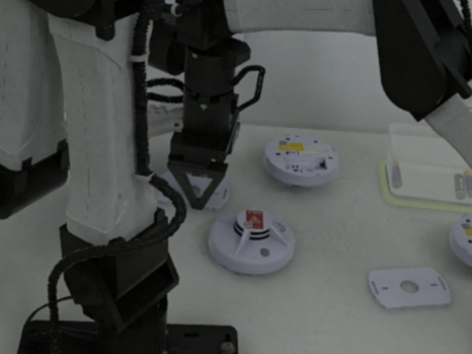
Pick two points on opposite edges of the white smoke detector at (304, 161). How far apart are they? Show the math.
Real span ≈ 9.7 cm
Edges: (263, 161), (339, 161)
Apparent span = 339 - 263 = 76 px
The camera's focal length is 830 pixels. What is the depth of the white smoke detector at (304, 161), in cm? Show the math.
Distance from the camera = focal length · real span / apparent span = 830 · 9.7 / 76 = 105.9 cm
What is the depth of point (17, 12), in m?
0.616
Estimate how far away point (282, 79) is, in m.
1.187
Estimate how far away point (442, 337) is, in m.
0.885
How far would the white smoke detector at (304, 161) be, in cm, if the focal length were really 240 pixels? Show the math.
Distance from the camera = focal length · real span / apparent span = 240 · 9.7 / 76 = 30.6 cm
